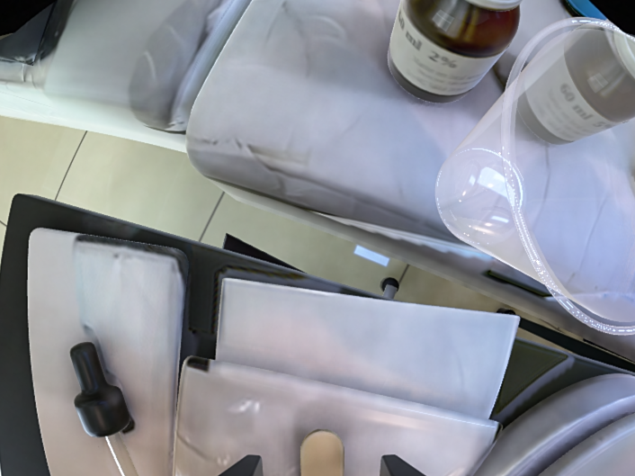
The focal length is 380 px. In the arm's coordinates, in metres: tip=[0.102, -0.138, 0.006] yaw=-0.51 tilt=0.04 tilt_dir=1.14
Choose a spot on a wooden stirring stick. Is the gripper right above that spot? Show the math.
Wooden stirring stick: at (328, 461)
Where the gripper would land: (321, 456)
Error right in the image ≈ 0.003 m
Error up in the image ≈ -0.002 m
Image right, in the arm's axes = (cos(yaw), sin(yaw)) = (cos(-0.51), sin(-0.51)) = (0.873, -0.488)
Image up, in the arm's axes = (-sin(yaw), cos(yaw)) = (0.488, 0.873)
Move = error right × image right + error up × image up = 0.003 × (0.873, -0.488) + (-0.002) × (0.488, 0.873) = (0.002, -0.003) m
New position = tip + move = (0.102, -0.138) + (0.002, -0.003) = (0.104, -0.141) m
Length of the move = √(0.002² + (-0.003)²) = 0.004 m
Lined up (within 0.02 m)? 0.004 < 0.02, so yes
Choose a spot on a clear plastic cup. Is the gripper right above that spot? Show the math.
Clear plastic cup: at (547, 207)
Where the gripper would land: (321, 456)
Error right in the image ≈ 0.093 m
Error up in the image ≈ 0.083 m
Image right, in the arm's axes = (cos(yaw), sin(yaw)) = (cos(-0.51), sin(-0.51)) = (0.873, -0.488)
Image up, in the arm's axes = (-sin(yaw), cos(yaw)) = (0.488, 0.873)
Move = error right × image right + error up × image up = 0.093 × (0.873, -0.488) + 0.083 × (0.488, 0.873) = (0.122, 0.027) m
New position = tip + move = (0.102, -0.138) + (0.122, 0.027) = (0.224, -0.111) m
Length of the move = √(0.122² + 0.027²) = 0.125 m
Lined up (within 0.02 m)? 0.125 ≥ 0.02, so no
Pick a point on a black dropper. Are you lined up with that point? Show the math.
Black dropper: at (93, 397)
Where the gripper would land: (321, 456)
Error right in the image ≈ -0.082 m
Error up in the image ≈ 0.012 m
Image right, in the arm's axes = (cos(yaw), sin(yaw)) = (cos(-0.51), sin(-0.51)) = (0.873, -0.488)
Image up, in the arm's axes = (-sin(yaw), cos(yaw)) = (0.488, 0.873)
Move = error right × image right + error up × image up = -0.082 × (0.873, -0.488) + 0.012 × (0.488, 0.873) = (-0.066, 0.050) m
New position = tip + move = (0.102, -0.138) + (-0.066, 0.050) = (0.036, -0.088) m
Length of the move = √((-0.066)² + 0.050²) = 0.083 m
Lined up (within 0.02 m)? 0.083 ≥ 0.02, so no
